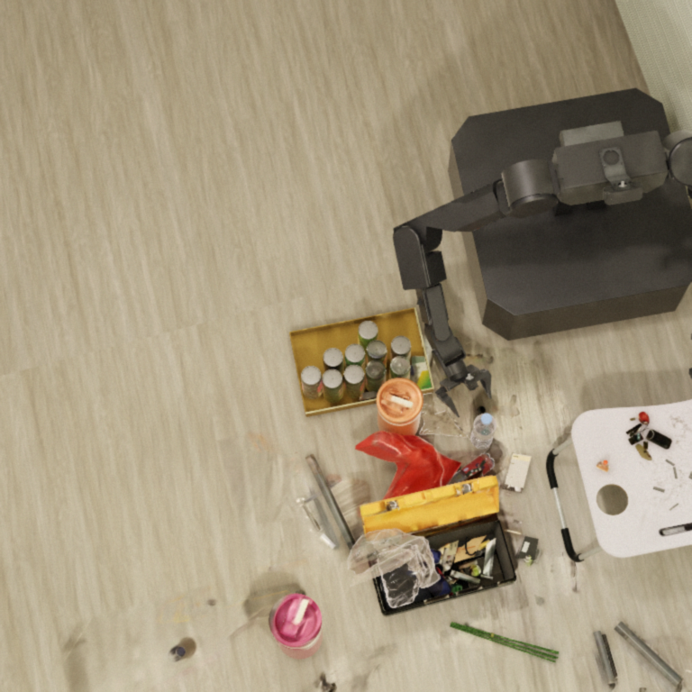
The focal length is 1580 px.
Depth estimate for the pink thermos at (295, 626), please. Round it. Approximately 4.0 metres
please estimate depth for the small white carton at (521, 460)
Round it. Approximately 4.4 metres
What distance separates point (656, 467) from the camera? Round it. Approximately 4.1 metres
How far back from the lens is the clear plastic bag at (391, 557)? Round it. Approximately 4.0 metres
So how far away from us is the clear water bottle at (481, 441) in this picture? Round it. Approximately 4.3 metres
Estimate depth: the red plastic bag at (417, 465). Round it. Approximately 4.3 metres
